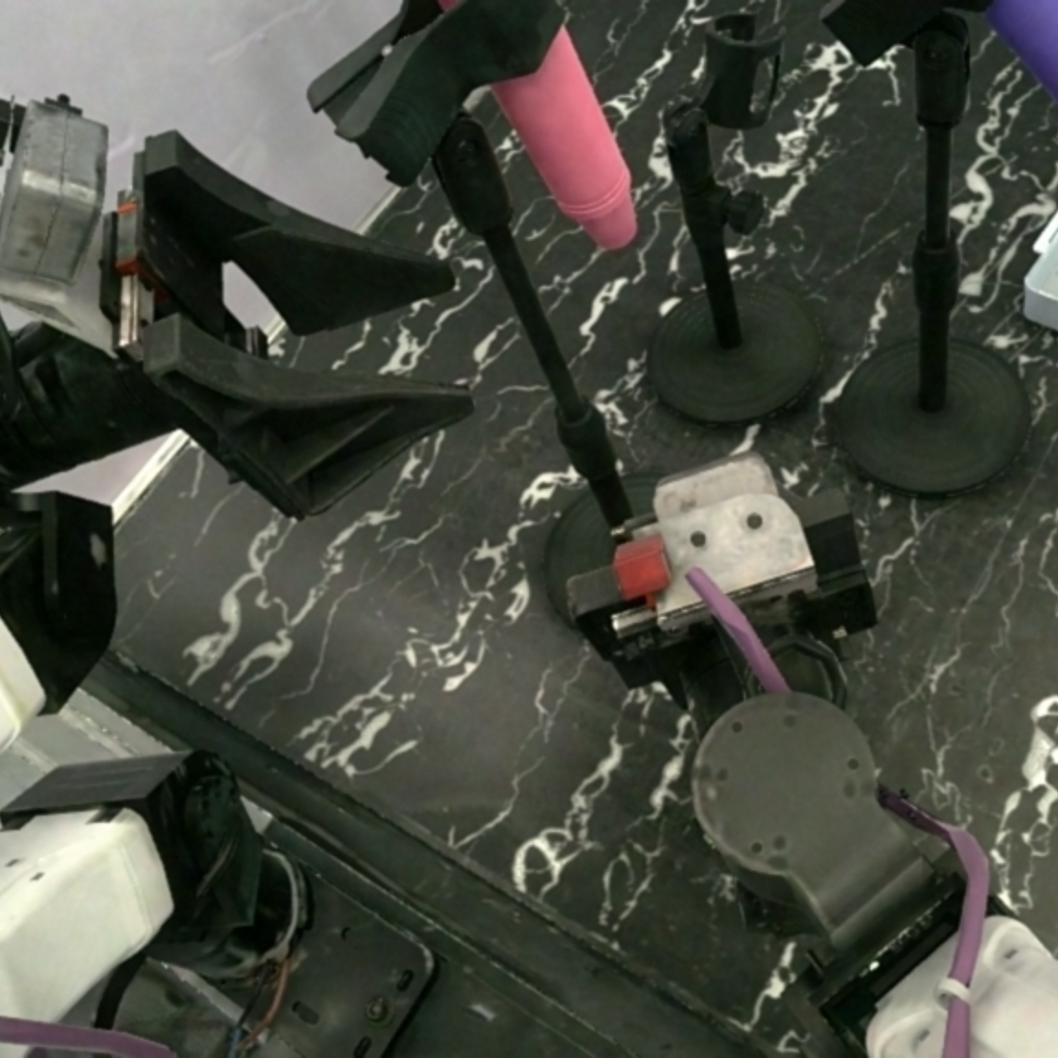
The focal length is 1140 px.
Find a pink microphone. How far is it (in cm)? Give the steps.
Pixel: (564, 136)
Edges: (534, 164), (609, 126)
Size in pixels = √((609 − 534)² + (164 − 126)²) = 84 px
True size ≈ 3.1 cm
Depth = focal length × true size / size in pixels = 1140 × 3.1 / 84 = 42.1 cm
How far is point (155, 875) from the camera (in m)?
0.466
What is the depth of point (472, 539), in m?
0.691
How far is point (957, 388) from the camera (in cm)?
66.0
